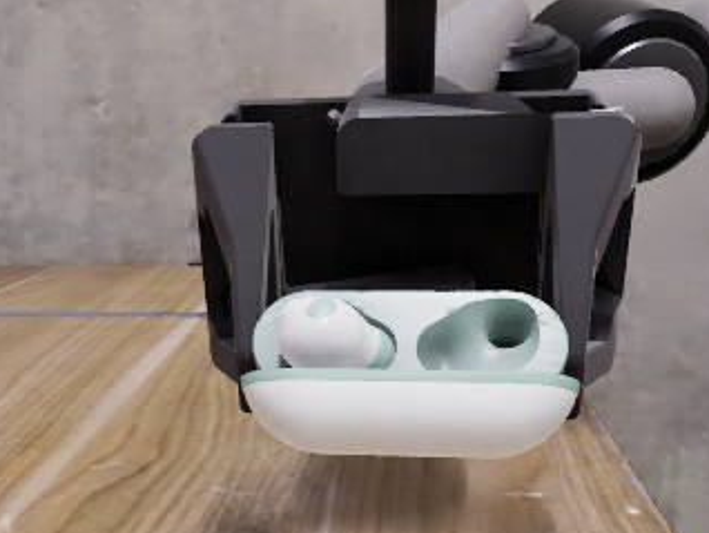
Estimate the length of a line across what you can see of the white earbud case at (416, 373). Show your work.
True size ≈ 6.0 cm
Edges: (256, 369), (572, 377)
Size in the image = √((572 - 256)² + (377 - 369)²) = 316 px
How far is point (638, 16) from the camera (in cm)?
35.6
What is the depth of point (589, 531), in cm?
32.3
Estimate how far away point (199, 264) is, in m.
0.901
